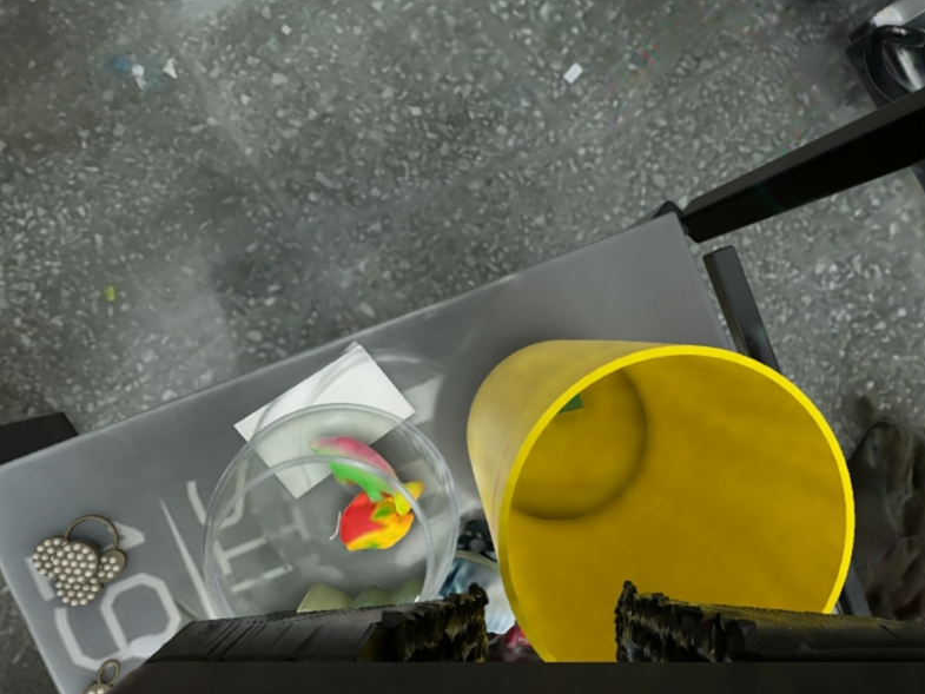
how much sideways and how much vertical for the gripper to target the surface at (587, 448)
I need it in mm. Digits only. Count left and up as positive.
[-17, +1]
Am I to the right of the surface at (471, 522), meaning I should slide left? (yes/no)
Yes.
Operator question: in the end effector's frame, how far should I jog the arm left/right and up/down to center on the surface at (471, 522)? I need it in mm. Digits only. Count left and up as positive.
[+34, -29]
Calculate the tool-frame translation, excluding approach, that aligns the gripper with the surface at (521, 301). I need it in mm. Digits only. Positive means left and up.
[+13, +67]
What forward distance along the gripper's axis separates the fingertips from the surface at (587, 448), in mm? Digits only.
173
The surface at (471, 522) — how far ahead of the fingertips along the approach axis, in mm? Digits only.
161
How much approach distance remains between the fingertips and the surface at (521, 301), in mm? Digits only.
174
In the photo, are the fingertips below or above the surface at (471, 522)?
Below.
